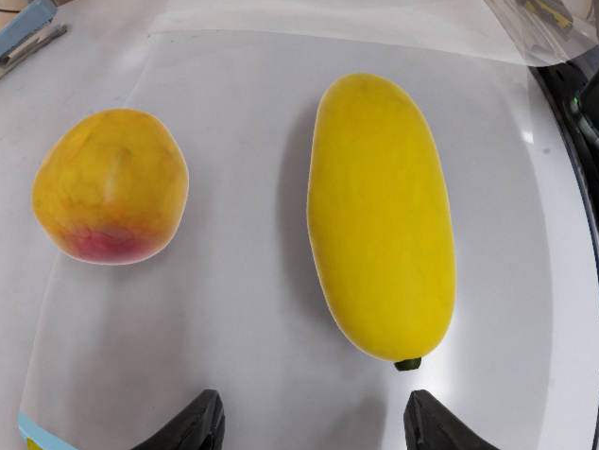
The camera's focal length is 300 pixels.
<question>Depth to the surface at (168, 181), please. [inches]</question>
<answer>Around 3.8in.</answer>
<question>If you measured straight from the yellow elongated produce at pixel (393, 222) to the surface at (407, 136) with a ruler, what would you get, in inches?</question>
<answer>approx 1.4in</answer>
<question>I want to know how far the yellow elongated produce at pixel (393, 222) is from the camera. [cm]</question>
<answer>Roughly 8.3cm from the viewpoint.</answer>
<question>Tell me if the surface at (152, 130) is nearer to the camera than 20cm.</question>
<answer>Yes</answer>
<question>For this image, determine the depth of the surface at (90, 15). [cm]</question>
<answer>It's 24.0cm away.</answer>
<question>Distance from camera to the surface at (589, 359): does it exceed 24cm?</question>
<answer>No</answer>
